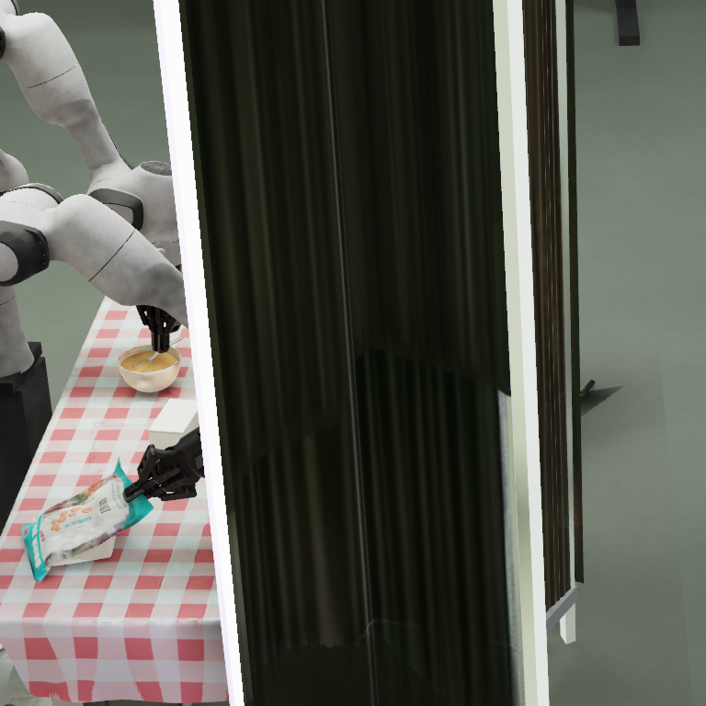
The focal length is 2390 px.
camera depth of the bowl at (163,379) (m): 4.30
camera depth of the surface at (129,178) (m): 4.21
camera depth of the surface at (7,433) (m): 4.43
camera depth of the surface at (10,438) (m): 4.43
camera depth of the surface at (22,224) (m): 3.64
